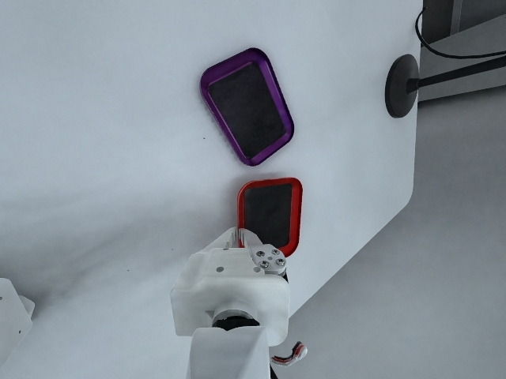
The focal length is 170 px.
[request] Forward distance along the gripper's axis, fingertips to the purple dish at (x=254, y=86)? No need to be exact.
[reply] About 4 cm.
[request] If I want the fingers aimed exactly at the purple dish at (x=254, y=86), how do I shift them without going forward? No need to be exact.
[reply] About 1 cm to the right and 16 cm up.
